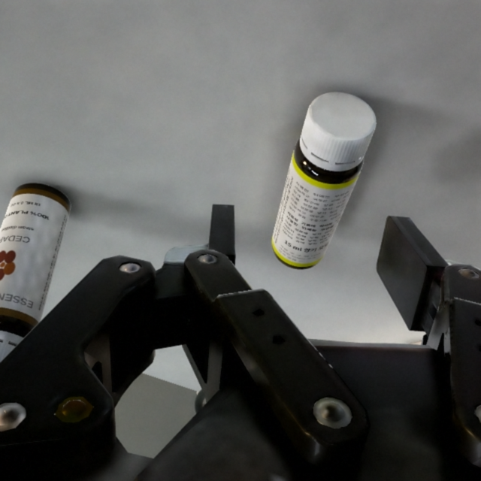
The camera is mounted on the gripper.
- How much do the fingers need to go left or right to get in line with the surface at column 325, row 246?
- Right by 1.2 centimeters.
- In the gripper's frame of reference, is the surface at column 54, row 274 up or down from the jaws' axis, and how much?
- Down by 6.4 centimeters.
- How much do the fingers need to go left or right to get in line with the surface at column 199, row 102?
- Left by 3.6 centimeters.
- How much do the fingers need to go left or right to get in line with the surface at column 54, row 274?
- Left by 12.4 centimeters.
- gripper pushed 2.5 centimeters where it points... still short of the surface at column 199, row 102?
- No.
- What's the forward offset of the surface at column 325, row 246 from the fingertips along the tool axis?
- About 2.1 centimeters.
